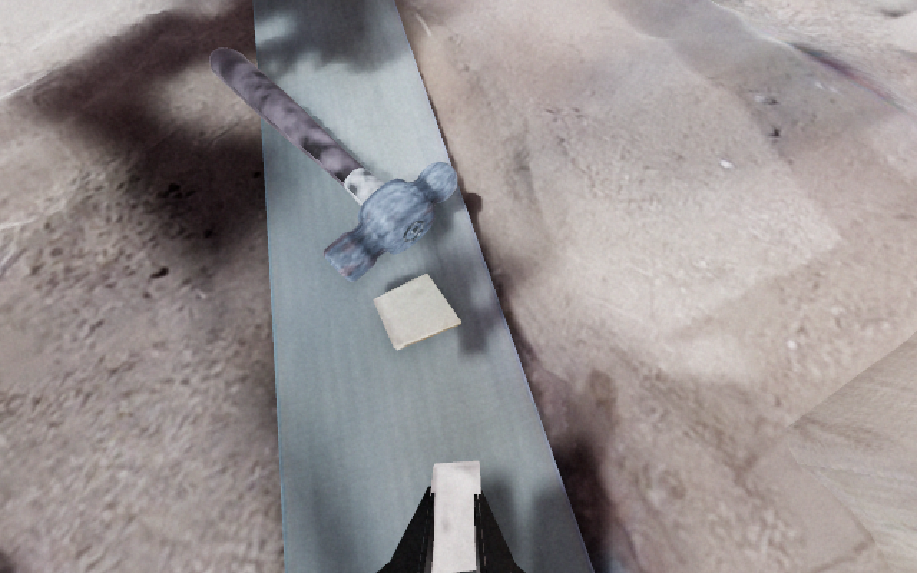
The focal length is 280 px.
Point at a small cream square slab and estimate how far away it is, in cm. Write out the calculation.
Position in the image: (426, 314)
Opposite edges: (385, 327), (445, 298)
Size in the image = √((445 - 385)² + (327 - 298)²) = 67 px
True size ≈ 3.7 cm
Depth = focal length · true size / size in the image = 280 · 3.7 / 67 = 15.5 cm
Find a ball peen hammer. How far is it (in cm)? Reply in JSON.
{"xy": [394, 229], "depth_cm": 15.8}
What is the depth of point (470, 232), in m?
0.19
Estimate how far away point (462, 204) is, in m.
0.20
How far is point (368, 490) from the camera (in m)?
0.14
